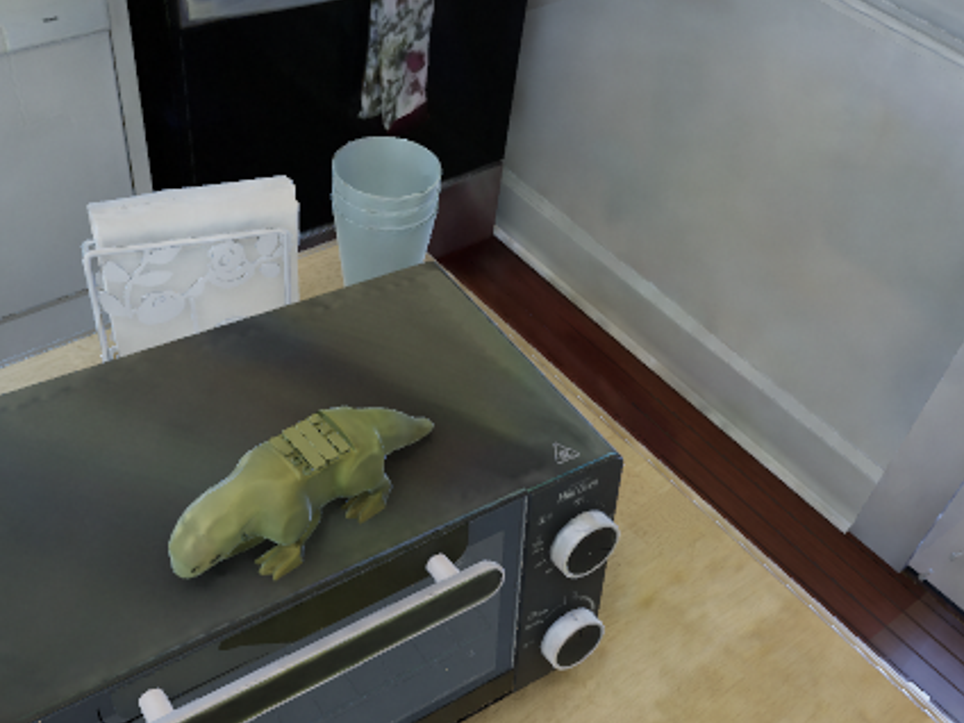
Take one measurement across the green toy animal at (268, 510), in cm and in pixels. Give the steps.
True size ≈ 14.8 cm
Edge pixels: (176, 572), (411, 416)
Size in the image = √((411 − 176)² + (572 − 416)²) = 282 px
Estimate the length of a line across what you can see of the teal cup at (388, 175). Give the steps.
True size ≈ 9.0 cm
Edge pixels: (334, 175), (441, 175)
Size in the image = 441 − 334 = 107 px
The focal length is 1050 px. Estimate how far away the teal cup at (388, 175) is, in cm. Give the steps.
Distance from the camera = focal length × true size / size in the image = 1050 × 9.0 / 107 = 88.3 cm
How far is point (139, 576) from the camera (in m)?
0.518
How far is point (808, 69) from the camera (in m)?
1.765
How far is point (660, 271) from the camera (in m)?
2.238
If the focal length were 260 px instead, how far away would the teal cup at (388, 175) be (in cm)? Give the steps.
Distance from the camera = focal length × true size / size in the image = 260 × 9.0 / 107 = 21.9 cm
